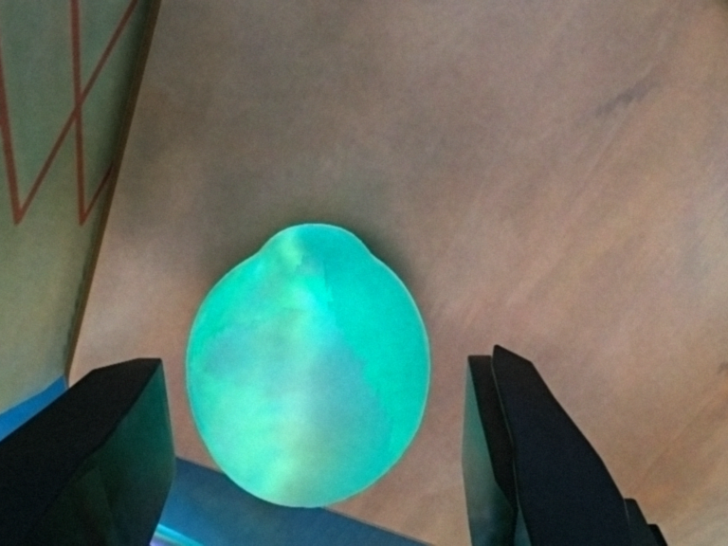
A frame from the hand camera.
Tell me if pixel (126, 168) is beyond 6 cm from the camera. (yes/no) Yes.
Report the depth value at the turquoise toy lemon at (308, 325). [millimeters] 101 mm.
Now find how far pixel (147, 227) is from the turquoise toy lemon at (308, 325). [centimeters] 6 cm.
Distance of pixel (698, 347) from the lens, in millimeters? 138 mm.
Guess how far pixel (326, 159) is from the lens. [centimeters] 13 cm.
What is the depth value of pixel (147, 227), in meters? 0.14 m.
